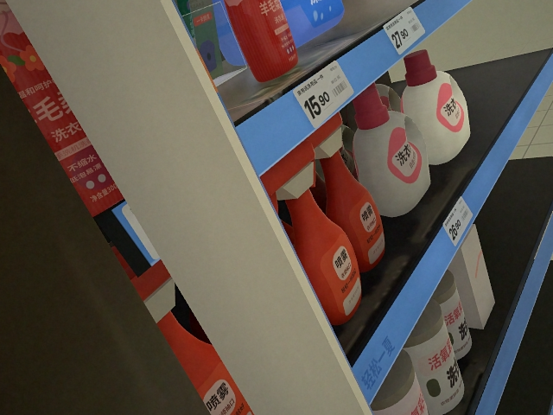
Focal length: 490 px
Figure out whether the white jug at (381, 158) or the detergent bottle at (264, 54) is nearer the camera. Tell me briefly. I'd say the detergent bottle.
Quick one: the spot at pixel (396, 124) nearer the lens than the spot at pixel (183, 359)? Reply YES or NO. NO
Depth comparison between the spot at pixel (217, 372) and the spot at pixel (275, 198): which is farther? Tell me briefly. The farther one is the spot at pixel (275, 198).
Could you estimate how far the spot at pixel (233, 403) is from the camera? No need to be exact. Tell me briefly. The spot at pixel (233, 403) sits about 17 inches away.
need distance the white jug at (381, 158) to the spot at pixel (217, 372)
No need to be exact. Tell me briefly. Straight line: 15 inches.
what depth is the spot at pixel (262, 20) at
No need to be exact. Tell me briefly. About 18 inches.
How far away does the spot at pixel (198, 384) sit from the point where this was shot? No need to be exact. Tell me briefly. Depth: 16 inches.
